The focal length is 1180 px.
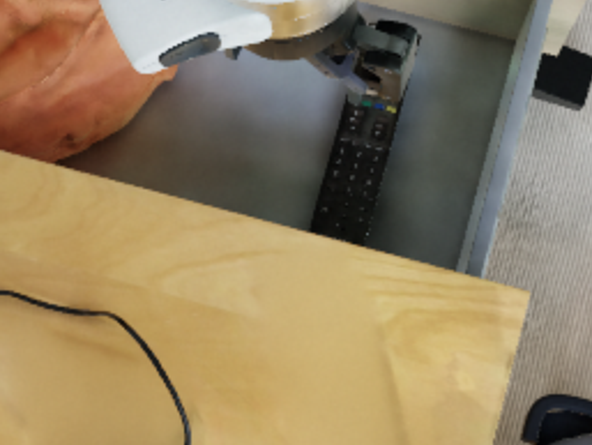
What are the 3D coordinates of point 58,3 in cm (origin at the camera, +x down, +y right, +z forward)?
(-17.0, -18.5, 91.6)

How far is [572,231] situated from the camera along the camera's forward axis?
1.546 m

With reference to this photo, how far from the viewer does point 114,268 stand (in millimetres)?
803

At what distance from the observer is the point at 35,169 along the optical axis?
0.818 meters

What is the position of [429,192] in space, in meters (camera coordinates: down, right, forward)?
(-0.026, 0.117, 1.034)

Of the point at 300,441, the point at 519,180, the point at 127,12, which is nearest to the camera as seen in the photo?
the point at 127,12

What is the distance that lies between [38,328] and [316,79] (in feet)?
1.250

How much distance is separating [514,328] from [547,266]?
78.2 cm

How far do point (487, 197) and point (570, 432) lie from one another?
31.6 cm

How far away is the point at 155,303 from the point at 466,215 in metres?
0.342

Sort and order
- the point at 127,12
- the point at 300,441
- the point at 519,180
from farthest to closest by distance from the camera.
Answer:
the point at 519,180
the point at 300,441
the point at 127,12

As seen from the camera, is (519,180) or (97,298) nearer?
(97,298)

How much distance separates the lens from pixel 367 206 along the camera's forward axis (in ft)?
3.305

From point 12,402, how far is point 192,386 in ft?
0.401

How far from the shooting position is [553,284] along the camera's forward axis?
153.6 centimetres

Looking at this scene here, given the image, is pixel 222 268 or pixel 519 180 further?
pixel 519 180

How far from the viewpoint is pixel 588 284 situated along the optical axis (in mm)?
1533

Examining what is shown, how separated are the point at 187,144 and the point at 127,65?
0.122 meters

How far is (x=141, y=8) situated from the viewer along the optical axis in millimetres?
543

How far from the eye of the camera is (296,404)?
2.559 feet

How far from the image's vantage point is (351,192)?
1008 mm

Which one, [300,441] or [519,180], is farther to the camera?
[519,180]

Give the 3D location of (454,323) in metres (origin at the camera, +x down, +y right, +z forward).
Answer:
(0.068, 0.106, 0.783)
